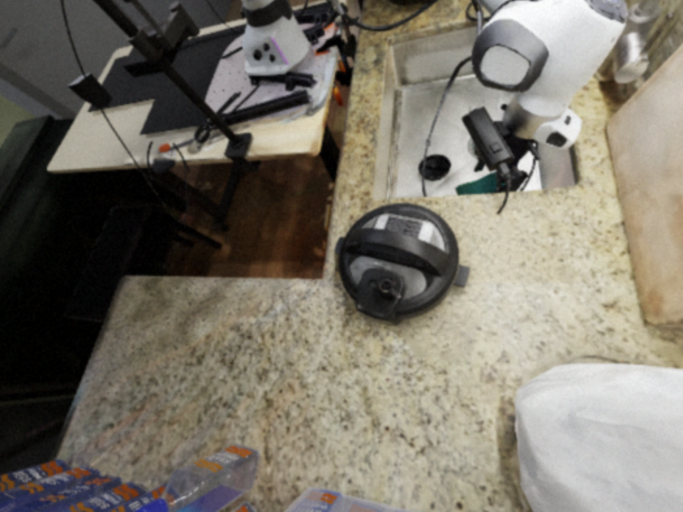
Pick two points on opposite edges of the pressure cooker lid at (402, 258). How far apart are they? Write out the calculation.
True size ~ 21.6 cm
Edge pixels: (345, 288), (454, 233)
Size in the image = sqrt((454 - 345)**2 + (288 - 233)**2) = 122 px
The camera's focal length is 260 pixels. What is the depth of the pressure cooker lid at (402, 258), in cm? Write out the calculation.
Distance = focal length * true size / size in the image = 260 * 21.6 / 122 = 46.0 cm
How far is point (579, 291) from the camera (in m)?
0.413
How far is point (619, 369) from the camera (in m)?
0.291
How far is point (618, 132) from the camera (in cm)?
45.0
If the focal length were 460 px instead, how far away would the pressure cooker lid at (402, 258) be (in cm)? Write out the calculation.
Distance = focal length * true size / size in the image = 460 * 21.6 / 122 = 81.4 cm
